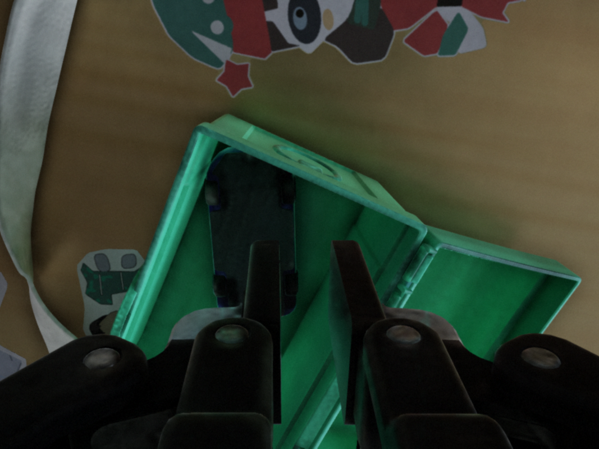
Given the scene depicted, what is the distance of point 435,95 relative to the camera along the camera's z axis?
0.207 meters

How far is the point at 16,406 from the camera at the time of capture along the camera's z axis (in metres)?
0.066

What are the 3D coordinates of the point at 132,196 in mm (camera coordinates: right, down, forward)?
(-69, -12, 222)

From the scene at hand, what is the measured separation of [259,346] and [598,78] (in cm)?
18.7

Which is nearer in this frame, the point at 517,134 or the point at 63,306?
the point at 517,134

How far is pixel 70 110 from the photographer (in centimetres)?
20.9

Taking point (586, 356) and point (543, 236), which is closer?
point (586, 356)

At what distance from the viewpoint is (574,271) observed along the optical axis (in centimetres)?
23.5

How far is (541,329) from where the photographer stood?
212 millimetres

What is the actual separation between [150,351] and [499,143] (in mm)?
175

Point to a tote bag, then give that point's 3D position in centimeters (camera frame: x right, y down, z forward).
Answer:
(17, 120), at (-10.3, -3.8, 19.5)

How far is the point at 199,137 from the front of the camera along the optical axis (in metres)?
0.156

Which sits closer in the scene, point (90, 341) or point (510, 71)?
point (90, 341)

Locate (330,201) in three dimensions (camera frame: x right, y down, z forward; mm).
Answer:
(12, -9, 220)

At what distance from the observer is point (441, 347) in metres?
0.079

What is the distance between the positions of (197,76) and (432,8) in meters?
0.089

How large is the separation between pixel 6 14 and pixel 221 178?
0.100 metres

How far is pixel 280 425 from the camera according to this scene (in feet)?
0.697
